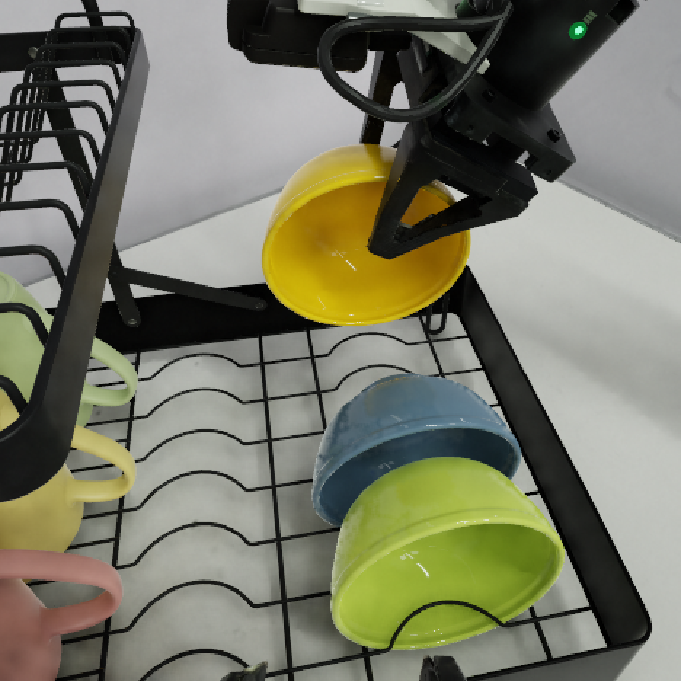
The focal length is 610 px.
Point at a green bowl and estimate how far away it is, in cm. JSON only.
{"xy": [416, 550], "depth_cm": 34.0}
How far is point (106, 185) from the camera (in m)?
0.195
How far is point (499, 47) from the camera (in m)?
0.243
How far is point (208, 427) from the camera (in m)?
0.435
